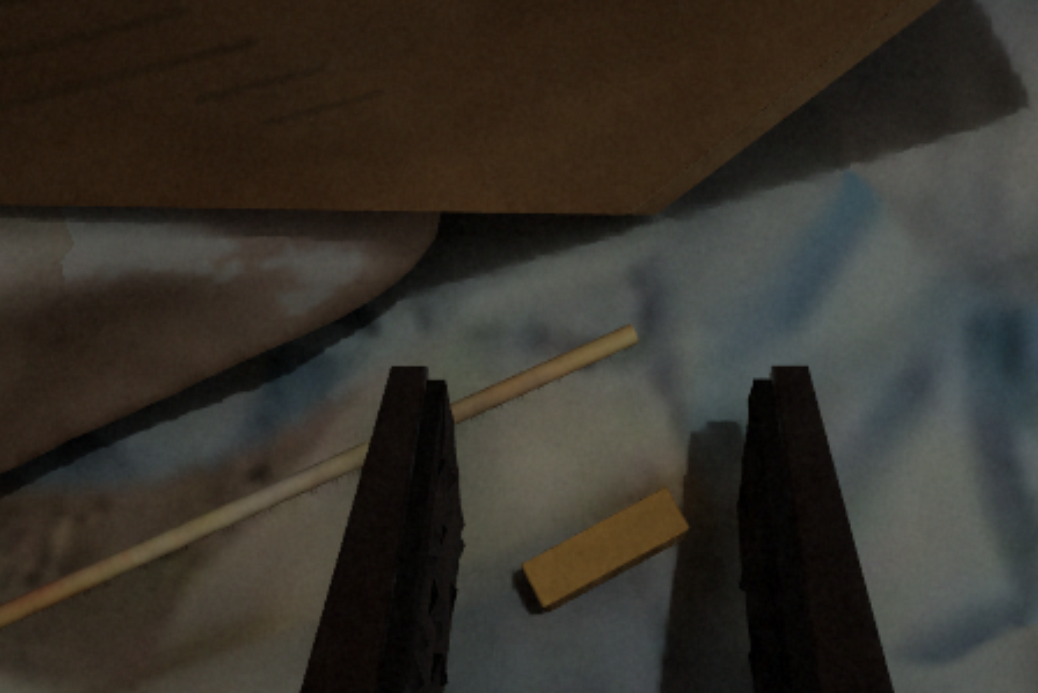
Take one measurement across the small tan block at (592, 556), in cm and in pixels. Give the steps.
Physical span ≈ 2.0 cm
Endpoints: (533, 589), (680, 510)
Apparent span = √((680 - 533)² + (589 - 510)²) = 167 px
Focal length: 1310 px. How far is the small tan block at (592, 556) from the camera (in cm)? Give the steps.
Distance from the camera = focal length × physical span / apparent span = 1310 × 2.0 / 167 = 15.7 cm
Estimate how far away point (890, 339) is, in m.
0.172
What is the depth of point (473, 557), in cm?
16.5
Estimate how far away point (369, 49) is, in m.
0.109
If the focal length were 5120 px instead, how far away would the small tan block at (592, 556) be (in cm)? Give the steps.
Distance from the camera = focal length × physical span / apparent span = 5120 × 2.0 / 167 = 61.3 cm
